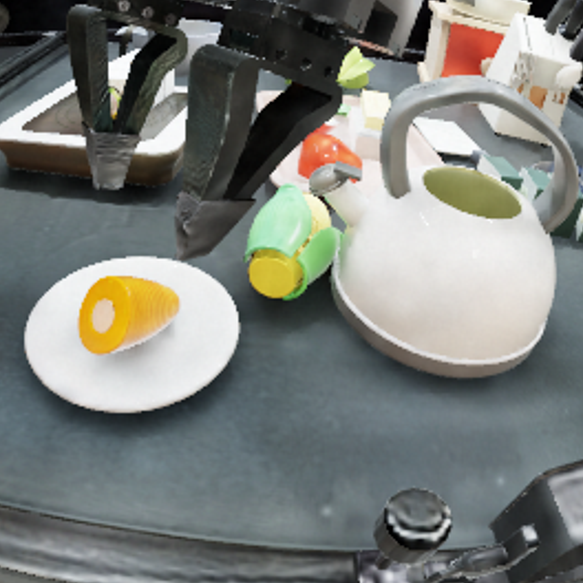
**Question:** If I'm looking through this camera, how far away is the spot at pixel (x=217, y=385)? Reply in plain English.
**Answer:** In this image, the depth of the spot at pixel (x=217, y=385) is roughly 0.216 meters.

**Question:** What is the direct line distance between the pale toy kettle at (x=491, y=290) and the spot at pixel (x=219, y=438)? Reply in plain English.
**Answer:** The direct distance between the pale toy kettle at (x=491, y=290) and the spot at pixel (x=219, y=438) works out to 0.129 meters.

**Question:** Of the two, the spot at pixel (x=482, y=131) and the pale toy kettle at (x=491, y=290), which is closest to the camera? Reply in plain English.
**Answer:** Measured from the camera, the closer of the spot at pixel (x=482, y=131) and the pale toy kettle at (x=491, y=290) is the pale toy kettle at (x=491, y=290).

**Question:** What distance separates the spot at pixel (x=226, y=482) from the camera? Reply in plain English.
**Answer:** The photo places the spot at pixel (x=226, y=482) at a depth of 0.180 meters.

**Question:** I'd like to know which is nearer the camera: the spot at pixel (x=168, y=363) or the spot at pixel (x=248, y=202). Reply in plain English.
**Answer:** In this photo, of the spot at pixel (x=168, y=363) and the spot at pixel (x=248, y=202), the one closer to the camera is the spot at pixel (x=248, y=202).

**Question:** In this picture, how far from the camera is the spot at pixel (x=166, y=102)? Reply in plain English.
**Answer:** Seen from the camera, the spot at pixel (x=166, y=102) lies at a depth of 0.380 meters.

